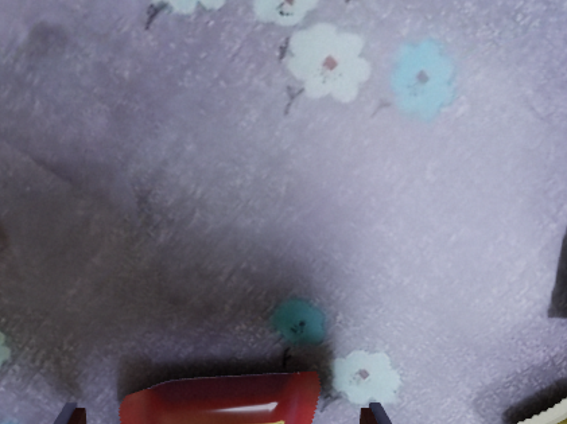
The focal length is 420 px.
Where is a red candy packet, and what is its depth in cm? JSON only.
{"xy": [257, 405], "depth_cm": 14.1}
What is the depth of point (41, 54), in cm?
13.4
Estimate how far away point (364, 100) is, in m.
0.137
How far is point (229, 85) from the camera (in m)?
0.136
